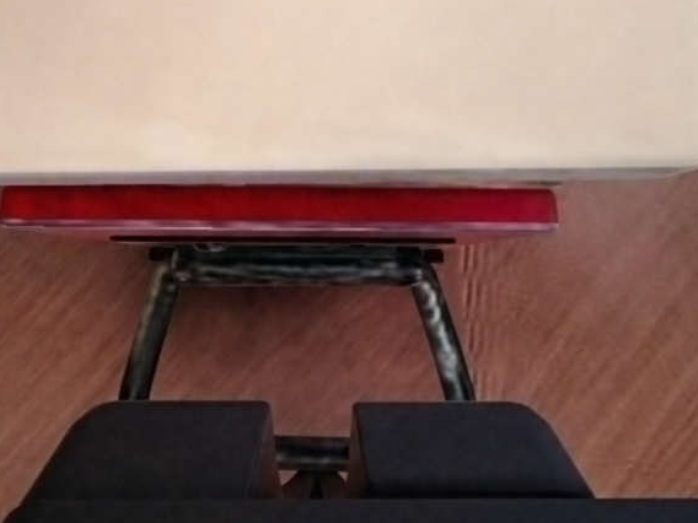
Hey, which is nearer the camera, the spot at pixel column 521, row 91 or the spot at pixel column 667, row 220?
spot at pixel column 521, row 91

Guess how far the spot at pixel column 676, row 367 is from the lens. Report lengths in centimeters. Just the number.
18.0

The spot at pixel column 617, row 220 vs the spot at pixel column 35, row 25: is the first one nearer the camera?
nope

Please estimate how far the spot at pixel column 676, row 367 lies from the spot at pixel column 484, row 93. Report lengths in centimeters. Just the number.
15.9

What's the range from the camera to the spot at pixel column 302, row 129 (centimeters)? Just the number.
6.8

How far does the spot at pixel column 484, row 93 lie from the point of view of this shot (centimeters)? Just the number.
7.0

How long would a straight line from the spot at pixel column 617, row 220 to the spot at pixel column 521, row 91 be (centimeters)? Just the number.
13.2

